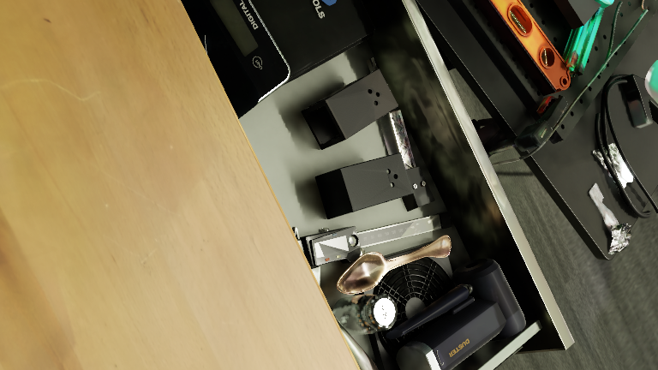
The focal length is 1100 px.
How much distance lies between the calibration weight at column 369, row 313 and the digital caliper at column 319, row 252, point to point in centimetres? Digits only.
8.1
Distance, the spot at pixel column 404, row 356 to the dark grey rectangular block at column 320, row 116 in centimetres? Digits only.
25.5
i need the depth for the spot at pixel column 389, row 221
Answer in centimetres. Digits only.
114.4
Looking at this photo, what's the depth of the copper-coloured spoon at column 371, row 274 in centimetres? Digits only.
109.7
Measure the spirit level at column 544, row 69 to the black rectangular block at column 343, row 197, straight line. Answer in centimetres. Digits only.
32.7
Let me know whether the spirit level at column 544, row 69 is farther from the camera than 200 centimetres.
no
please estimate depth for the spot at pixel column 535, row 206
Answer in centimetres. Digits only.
243.1
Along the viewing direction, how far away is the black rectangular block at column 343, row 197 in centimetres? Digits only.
107.0
